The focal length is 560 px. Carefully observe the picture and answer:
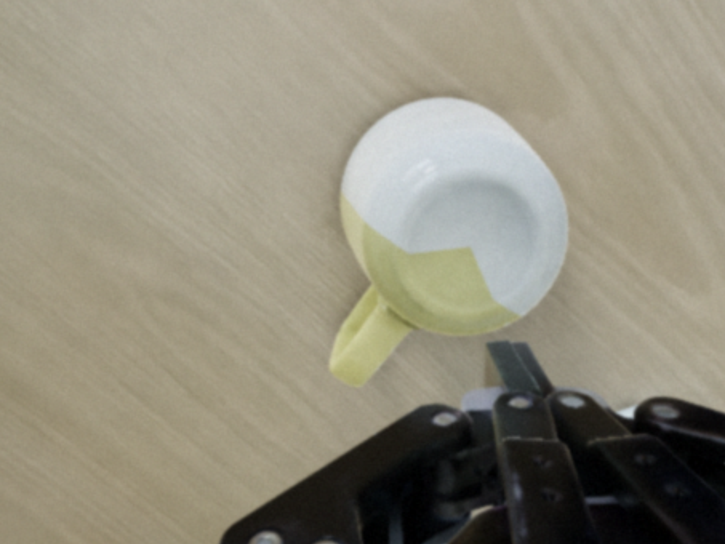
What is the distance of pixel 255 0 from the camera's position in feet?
0.88

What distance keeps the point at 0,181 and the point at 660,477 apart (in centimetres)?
31.9

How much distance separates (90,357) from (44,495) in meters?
0.10

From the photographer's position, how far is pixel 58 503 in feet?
1.14

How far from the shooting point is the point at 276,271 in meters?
0.30

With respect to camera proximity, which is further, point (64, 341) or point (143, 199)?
point (64, 341)

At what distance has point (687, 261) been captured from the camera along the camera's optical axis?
0.975 feet

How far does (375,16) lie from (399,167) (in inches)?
4.39

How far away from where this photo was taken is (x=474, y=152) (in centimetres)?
18.8

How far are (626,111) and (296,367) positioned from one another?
217 mm

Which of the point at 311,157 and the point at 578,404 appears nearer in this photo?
the point at 578,404

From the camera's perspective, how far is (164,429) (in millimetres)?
331

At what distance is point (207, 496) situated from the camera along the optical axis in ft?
1.12

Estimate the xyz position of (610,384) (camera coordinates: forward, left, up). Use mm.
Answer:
(317, -143, -65)

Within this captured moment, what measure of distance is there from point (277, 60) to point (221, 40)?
0.03m

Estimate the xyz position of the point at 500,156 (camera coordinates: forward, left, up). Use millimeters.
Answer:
(188, -46, 38)

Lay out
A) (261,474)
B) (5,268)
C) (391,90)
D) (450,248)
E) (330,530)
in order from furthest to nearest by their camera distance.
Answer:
(261,474), (5,268), (391,90), (450,248), (330,530)

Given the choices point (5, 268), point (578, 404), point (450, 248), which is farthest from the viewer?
point (5, 268)

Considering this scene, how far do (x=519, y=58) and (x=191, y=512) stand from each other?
1.047 feet

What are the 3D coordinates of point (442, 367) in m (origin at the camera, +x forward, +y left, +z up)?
(0.317, -0.046, -0.054)

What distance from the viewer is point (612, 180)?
287 millimetres

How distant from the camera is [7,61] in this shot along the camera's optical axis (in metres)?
0.28

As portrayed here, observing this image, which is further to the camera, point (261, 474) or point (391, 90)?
point (261, 474)
